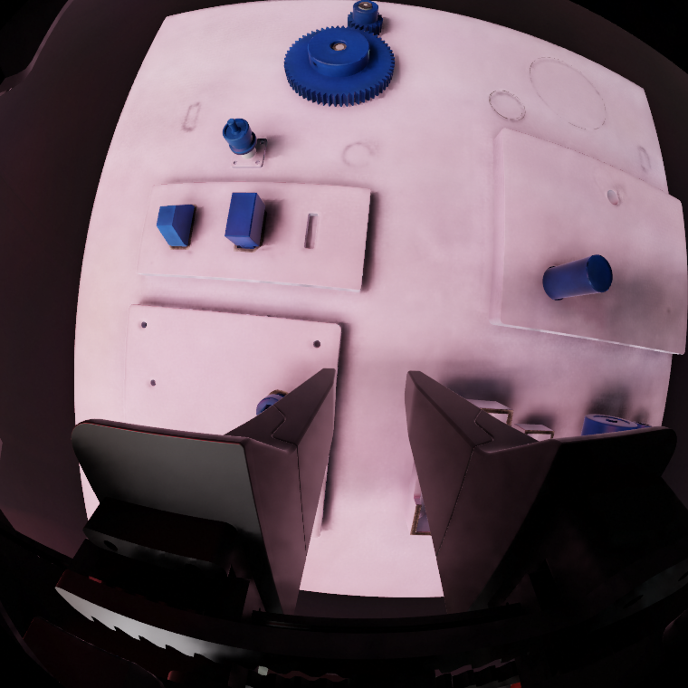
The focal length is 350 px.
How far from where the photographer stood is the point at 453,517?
2.58 inches

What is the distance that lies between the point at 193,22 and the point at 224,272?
0.672 ft

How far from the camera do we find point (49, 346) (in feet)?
0.571

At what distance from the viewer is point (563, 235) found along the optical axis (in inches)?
5.78

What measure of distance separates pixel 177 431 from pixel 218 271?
0.432 feet

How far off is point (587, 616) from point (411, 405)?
0.252 ft

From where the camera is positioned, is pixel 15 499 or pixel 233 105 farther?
pixel 15 499

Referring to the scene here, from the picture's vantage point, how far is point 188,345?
157 millimetres

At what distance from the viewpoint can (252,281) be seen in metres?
0.163

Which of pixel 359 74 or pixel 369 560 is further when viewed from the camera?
pixel 369 560

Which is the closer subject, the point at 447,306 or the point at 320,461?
the point at 320,461

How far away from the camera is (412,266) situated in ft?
0.533

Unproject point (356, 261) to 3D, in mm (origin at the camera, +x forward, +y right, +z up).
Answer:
(154, 6, 37)

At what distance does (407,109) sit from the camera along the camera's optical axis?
0.520 ft

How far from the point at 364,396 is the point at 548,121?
19.9 cm

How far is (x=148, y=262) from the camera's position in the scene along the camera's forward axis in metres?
0.155

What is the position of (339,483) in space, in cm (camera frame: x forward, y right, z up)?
(16.7, -0.3, -7.1)
